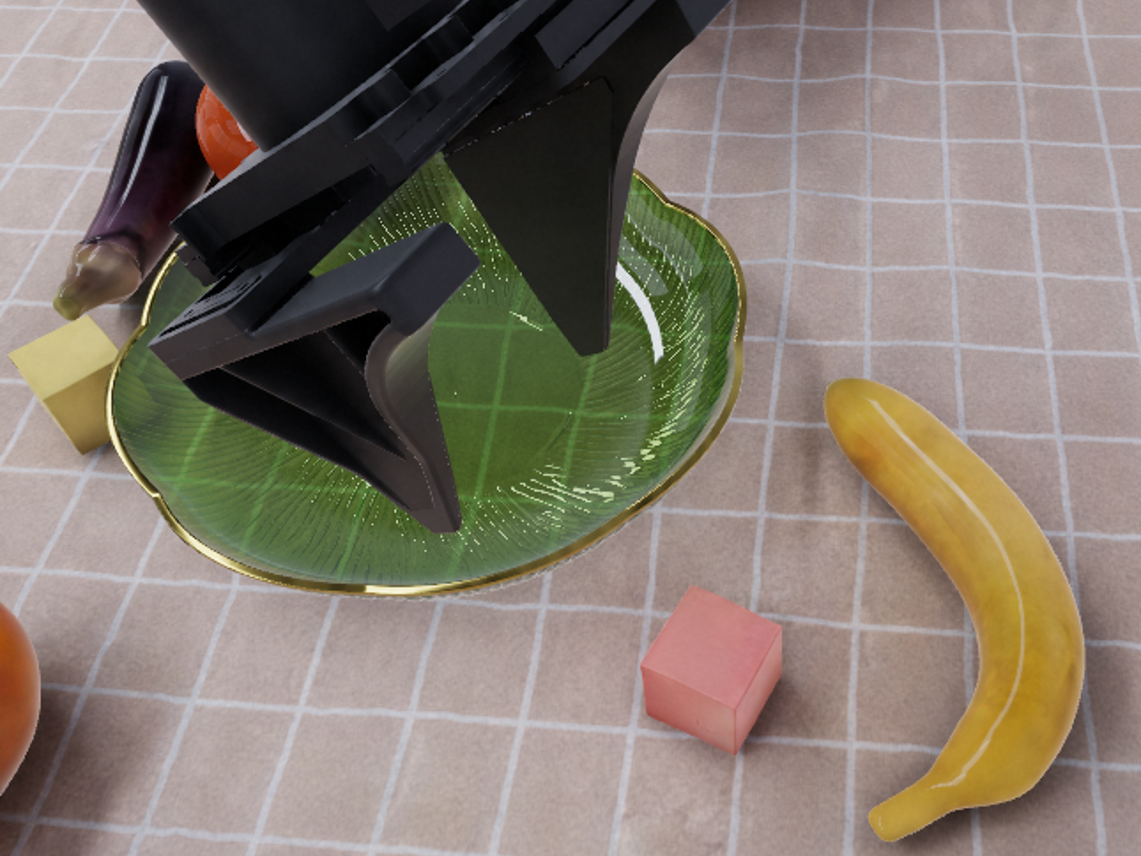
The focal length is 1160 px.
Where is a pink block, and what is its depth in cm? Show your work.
Location: (726, 687)
Endpoints: (680, 730), (741, 606)
Size in pixels = sqrt((741 - 680)^2 + (730 - 606)^2) = 138 px
Actual size ≈ 4.7 cm
Distance from the camera = focal length * actual size / size in pixels = 1160 * 4.7 / 138 = 39.5 cm
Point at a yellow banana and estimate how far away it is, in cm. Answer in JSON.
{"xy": [1026, 588], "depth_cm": 37.9}
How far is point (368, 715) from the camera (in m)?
0.402
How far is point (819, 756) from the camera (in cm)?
38.8
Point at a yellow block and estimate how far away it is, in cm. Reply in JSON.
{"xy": [78, 359], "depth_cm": 45.9}
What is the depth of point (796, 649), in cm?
41.0
